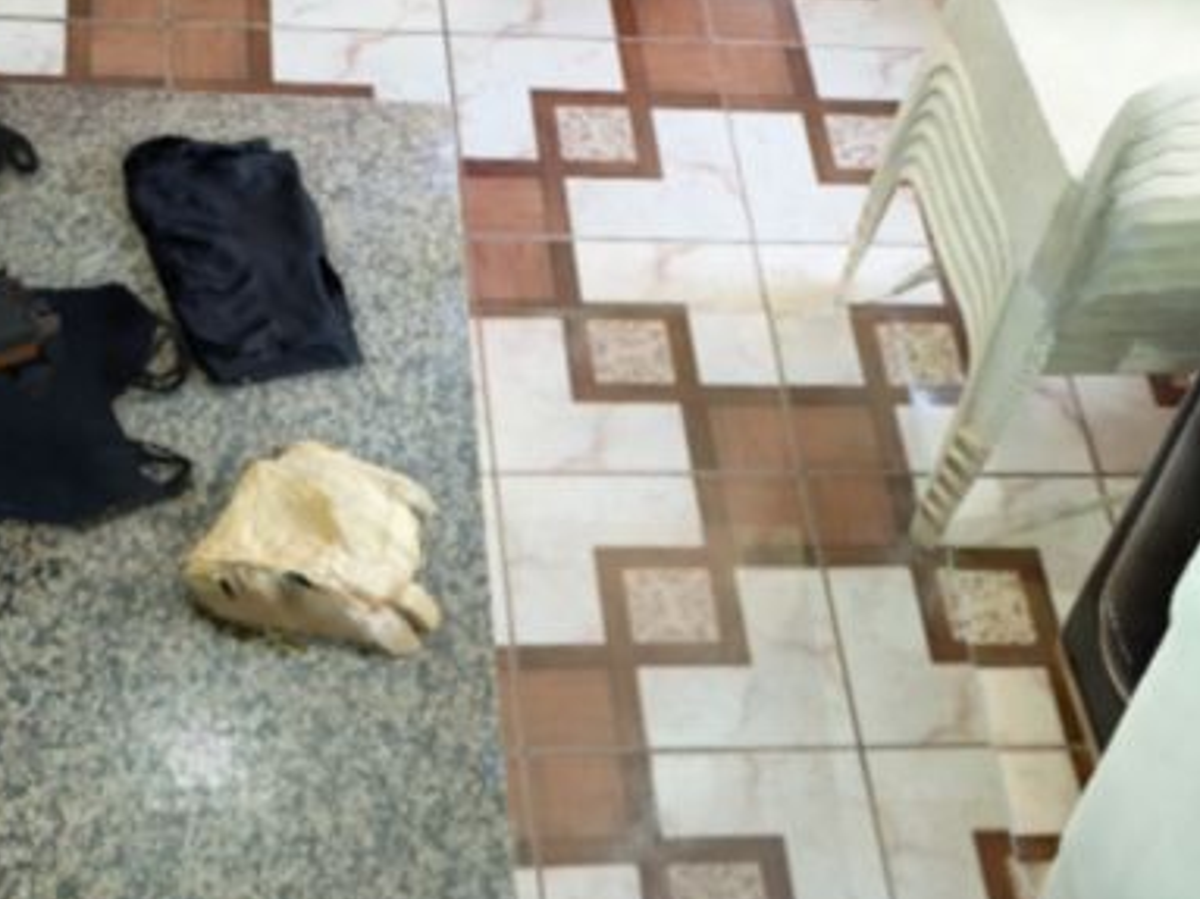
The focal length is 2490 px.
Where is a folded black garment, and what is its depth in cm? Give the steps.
Location: (227, 302)
Edges: (160, 282), (322, 228)
Apparent size = sqrt((322 - 160)^2 + (282 - 228)^2) = 171 px
Physical size ≈ 21.8 cm
Distance from the camera = focal length * physical size / apparent size = 2490 * 21.8 / 171 = 317.4 cm
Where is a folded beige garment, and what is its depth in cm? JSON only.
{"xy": [336, 512], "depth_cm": 274.7}
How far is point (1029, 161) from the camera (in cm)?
350.3
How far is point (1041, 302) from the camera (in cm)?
352.7
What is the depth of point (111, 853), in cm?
249.2
